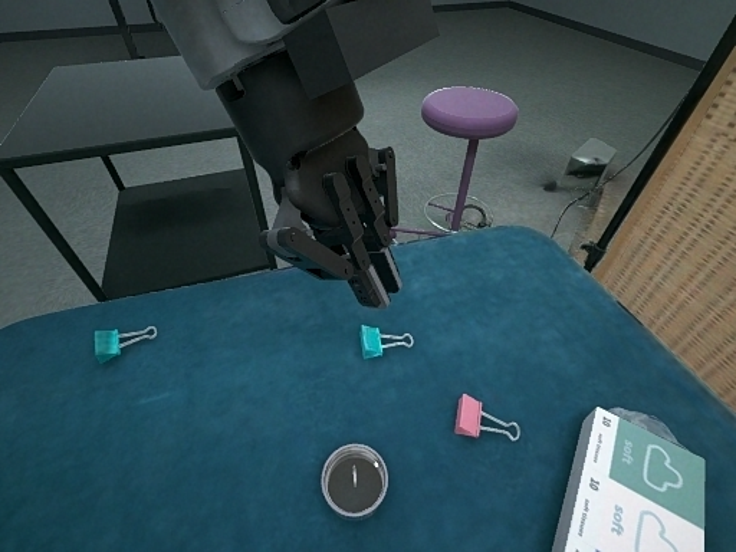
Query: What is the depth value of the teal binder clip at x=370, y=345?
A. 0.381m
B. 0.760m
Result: A.
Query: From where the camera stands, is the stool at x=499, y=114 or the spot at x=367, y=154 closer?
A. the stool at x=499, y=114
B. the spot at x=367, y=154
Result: B.
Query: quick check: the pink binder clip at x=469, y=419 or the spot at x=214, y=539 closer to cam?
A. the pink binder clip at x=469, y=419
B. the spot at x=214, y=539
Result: B.
